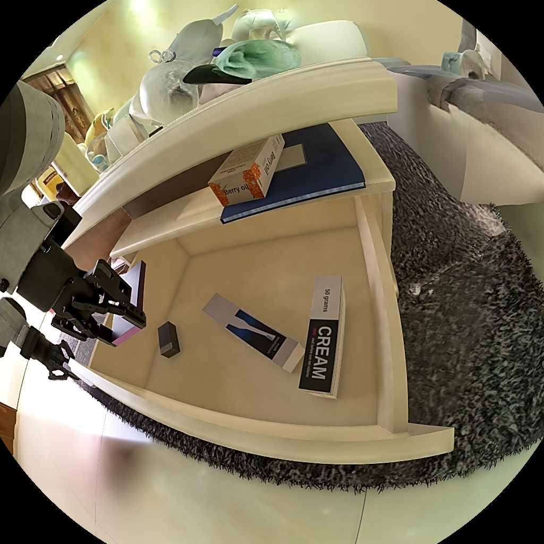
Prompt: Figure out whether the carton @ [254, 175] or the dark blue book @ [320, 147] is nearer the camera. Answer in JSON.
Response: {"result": "carton"}

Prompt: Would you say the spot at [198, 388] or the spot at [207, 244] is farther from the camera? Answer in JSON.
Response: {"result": "spot at [207, 244]"}

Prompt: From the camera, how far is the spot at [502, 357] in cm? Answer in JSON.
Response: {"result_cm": 23.1}

